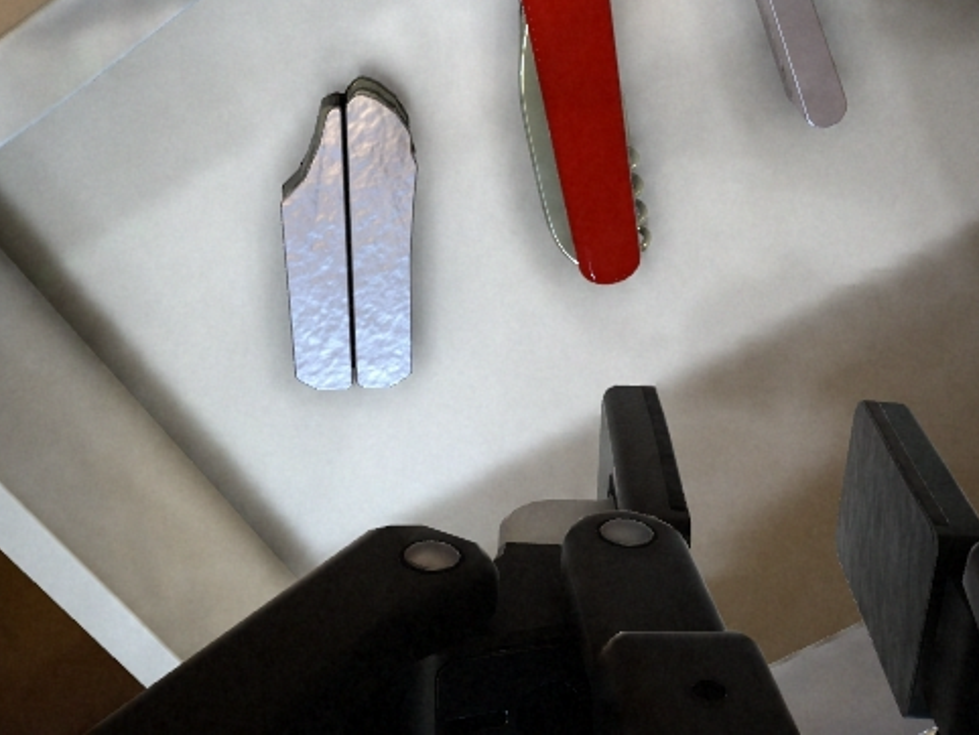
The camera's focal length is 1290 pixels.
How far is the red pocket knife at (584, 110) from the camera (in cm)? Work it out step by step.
Physical size ≈ 2.5 cm
Endpoints: (524, 121), (625, 103)
Size in pixels = sqrt((625 - 524)^2 + (121 - 103)^2) = 103 px
Depth = focal length * physical size / size in pixels = 1290 * 2.5 / 103 = 31.3 cm
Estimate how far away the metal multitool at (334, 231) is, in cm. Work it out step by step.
Physical size ≈ 3.3 cm
Endpoints: (282, 230), (411, 234)
Size in pixels = sqrt((411 - 282)^2 + (234 - 230)^2) = 129 px
Depth = focal length * physical size / size in pixels = 1290 * 3.3 / 129 = 33.0 cm
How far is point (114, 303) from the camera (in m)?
0.351
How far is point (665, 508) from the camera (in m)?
0.131
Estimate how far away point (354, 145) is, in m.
0.321
